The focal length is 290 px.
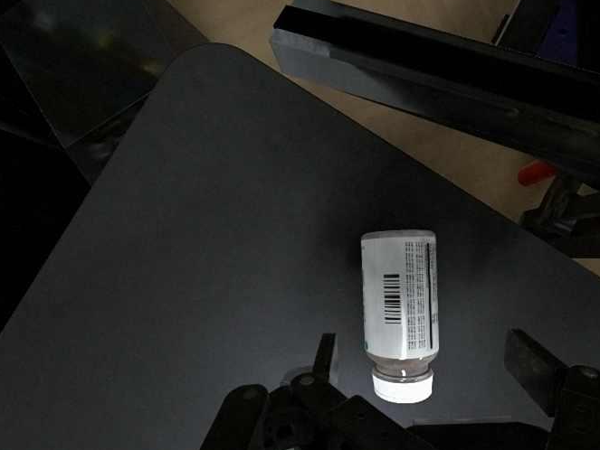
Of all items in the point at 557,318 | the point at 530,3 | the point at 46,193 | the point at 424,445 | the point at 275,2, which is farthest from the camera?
the point at 275,2

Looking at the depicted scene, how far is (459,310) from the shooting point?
0.195 m

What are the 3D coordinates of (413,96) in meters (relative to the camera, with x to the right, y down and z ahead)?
(0.068, -0.072, 0.165)

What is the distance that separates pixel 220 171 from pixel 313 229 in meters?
0.084

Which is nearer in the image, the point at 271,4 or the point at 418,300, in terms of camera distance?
the point at 418,300

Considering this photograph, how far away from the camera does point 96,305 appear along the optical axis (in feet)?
0.841

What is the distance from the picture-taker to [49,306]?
26.4cm

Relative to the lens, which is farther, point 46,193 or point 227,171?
point 46,193

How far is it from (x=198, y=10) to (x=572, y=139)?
1256mm

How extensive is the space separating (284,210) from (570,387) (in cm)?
19.6

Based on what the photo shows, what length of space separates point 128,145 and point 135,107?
1.775 ft

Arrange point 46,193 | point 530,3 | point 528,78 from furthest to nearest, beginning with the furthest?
1. point 46,193
2. point 530,3
3. point 528,78

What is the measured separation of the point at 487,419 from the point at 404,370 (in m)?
0.097

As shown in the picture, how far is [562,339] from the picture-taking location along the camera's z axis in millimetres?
175

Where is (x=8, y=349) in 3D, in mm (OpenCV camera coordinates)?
(-213, 100, 267)

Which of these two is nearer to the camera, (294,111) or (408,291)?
(408,291)

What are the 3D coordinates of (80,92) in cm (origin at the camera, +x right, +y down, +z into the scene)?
(-42.1, -25.9, 75.6)

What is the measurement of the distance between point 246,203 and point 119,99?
626 millimetres

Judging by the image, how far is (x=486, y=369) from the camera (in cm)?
18.5

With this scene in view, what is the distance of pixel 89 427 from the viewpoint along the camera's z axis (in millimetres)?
247

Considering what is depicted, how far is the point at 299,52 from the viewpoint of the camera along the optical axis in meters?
0.173

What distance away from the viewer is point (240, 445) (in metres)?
0.074

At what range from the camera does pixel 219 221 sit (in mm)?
243
